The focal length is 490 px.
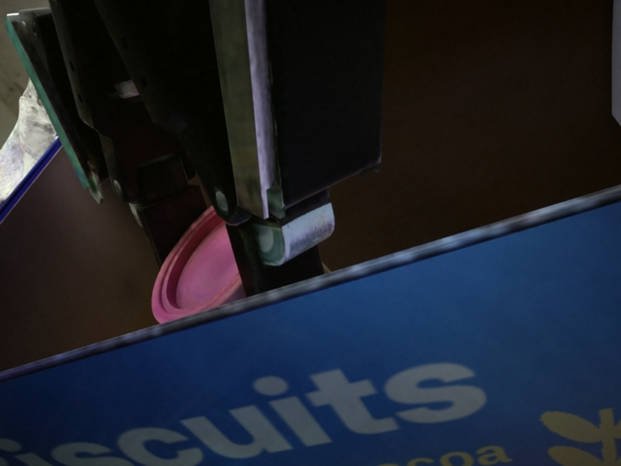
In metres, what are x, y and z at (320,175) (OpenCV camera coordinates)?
(0.002, -0.011, 0.092)

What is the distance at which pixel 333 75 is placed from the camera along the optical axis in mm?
85

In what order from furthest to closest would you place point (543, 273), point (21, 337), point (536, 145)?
point (536, 145) > point (21, 337) > point (543, 273)

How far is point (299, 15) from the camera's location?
0.247 ft

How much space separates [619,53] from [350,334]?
0.609 ft

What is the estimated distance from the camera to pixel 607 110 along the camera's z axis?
220mm

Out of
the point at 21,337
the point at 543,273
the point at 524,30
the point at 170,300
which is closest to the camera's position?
the point at 543,273

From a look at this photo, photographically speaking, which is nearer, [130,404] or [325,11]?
[325,11]

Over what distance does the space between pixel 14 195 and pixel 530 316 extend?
19.8 cm

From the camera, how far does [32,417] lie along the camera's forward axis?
0.107 m

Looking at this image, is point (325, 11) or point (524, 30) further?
point (524, 30)

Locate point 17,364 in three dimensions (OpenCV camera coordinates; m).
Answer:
(-0.101, 0.046, 0.168)

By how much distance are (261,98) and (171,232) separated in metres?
0.094

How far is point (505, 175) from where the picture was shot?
0.242m

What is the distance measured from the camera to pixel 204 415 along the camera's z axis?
0.335 ft

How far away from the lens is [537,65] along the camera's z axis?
20.9cm

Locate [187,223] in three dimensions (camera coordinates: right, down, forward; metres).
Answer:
(-0.042, -0.003, 0.165)

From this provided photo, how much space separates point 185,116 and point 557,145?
194mm

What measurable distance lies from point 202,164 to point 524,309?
2.80 inches

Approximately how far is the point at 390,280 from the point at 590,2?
0.182 metres

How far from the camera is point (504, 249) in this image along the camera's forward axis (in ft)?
0.233

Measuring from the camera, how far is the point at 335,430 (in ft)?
0.338
